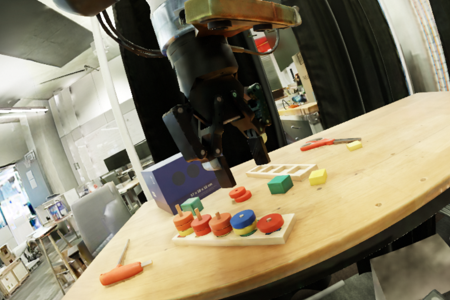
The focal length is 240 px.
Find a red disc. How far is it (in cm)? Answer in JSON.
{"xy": [277, 217], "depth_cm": 30.9}
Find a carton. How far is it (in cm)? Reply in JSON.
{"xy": [436, 265], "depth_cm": 62.1}
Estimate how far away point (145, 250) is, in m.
0.401
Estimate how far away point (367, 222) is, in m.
0.255
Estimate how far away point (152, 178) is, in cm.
55.2
